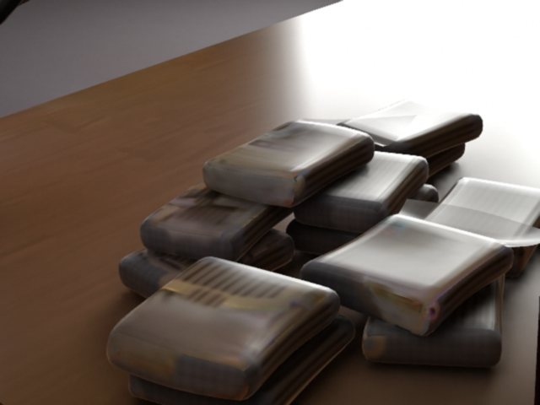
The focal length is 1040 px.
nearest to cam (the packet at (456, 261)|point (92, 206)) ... packet at (456, 261)
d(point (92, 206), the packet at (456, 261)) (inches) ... 9.1
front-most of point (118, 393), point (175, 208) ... point (118, 393)
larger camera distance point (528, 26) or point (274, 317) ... point (528, 26)
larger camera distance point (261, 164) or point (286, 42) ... point (286, 42)
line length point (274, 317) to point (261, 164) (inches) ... 4.4
